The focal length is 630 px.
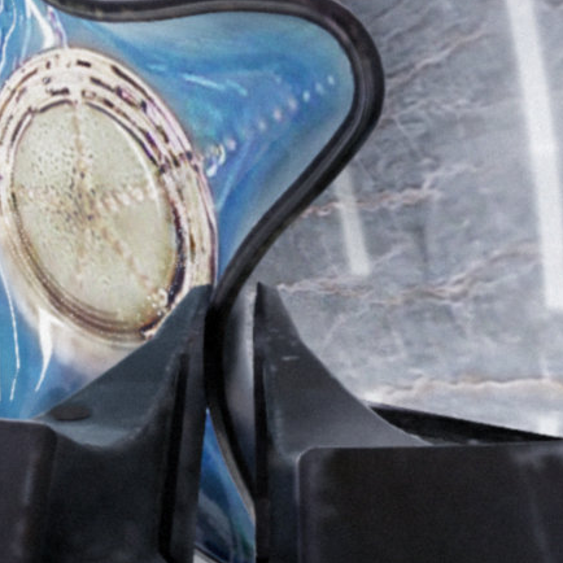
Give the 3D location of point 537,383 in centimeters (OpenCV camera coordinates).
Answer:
(7.4, 2.9, 17.0)

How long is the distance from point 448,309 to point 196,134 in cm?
8.7

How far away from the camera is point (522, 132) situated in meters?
0.14

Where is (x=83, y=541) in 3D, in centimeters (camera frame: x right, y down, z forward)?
(-1.6, 2.1, 4.6)

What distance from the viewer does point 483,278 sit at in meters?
0.17

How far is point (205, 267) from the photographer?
0.16 m

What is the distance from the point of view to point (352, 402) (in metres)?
0.09

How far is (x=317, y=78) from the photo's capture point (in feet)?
0.35

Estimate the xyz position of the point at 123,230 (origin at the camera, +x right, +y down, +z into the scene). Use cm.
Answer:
(-4.5, -1.5, 17.7)

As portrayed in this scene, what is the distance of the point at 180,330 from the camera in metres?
0.12

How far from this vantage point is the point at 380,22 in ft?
0.50

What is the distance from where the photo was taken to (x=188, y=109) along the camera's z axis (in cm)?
14.3

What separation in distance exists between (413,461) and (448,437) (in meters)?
0.17

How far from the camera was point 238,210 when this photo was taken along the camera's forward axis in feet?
0.47
